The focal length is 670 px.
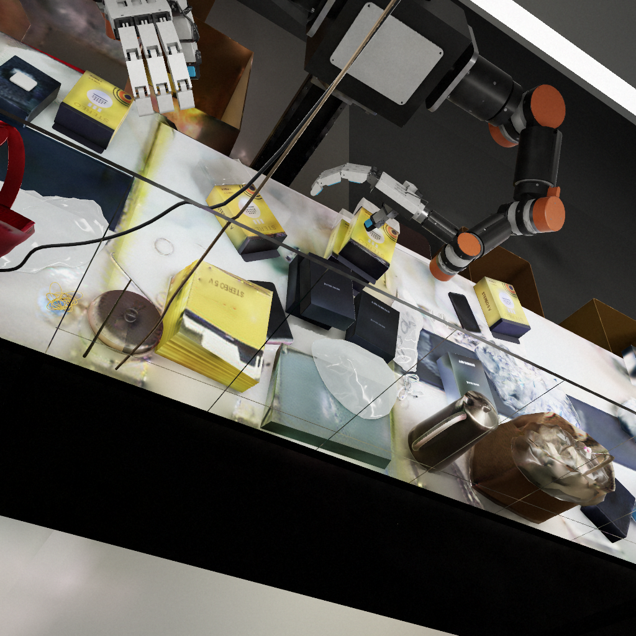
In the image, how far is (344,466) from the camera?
1478mm

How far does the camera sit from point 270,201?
1855 millimetres

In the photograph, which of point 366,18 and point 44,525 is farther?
point 44,525

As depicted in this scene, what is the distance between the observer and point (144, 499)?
193.2cm

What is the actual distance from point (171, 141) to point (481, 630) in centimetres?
189.2

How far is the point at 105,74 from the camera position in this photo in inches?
118.15

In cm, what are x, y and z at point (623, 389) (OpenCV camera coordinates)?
(105.8, 24.6, 232.0)

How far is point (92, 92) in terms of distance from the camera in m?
1.627

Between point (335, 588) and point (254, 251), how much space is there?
1.118 meters

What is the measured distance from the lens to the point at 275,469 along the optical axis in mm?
2241

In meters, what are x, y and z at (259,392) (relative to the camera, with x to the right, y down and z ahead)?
(-0.126, 0.159, 1.432)

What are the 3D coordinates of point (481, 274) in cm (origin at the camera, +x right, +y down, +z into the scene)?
(75.3, -20.1, 308.0)

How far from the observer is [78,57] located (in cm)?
296.8

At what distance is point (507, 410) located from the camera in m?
1.878

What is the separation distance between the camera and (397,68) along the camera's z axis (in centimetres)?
165.5

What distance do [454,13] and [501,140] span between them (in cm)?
38.2

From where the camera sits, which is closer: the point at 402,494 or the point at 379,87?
the point at 379,87

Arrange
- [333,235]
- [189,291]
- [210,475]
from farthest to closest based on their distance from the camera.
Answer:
[210,475] → [333,235] → [189,291]

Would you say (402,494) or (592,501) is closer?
(592,501)

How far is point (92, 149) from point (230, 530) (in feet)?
3.800

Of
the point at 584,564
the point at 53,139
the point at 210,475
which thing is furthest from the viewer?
the point at 584,564

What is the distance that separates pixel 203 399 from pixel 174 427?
2.747 ft

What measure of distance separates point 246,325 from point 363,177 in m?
0.443
